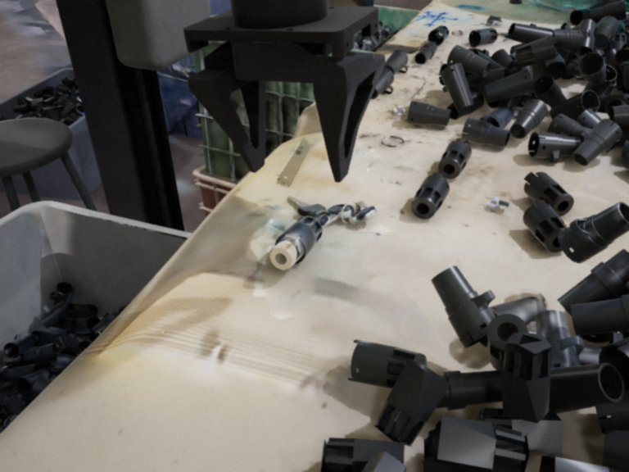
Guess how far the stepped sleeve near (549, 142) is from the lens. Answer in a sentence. It's 58.3 cm away.
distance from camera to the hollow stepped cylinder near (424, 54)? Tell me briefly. Roughly 84.6 cm.
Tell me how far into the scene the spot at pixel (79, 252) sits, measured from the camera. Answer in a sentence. I'd say 94.4 cm.
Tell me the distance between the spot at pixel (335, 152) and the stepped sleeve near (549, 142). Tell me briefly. Approximately 30.8 cm.
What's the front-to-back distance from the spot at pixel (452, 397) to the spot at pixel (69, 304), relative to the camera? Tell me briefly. Just about 64.0 cm.
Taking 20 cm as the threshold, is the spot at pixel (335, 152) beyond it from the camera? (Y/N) Y
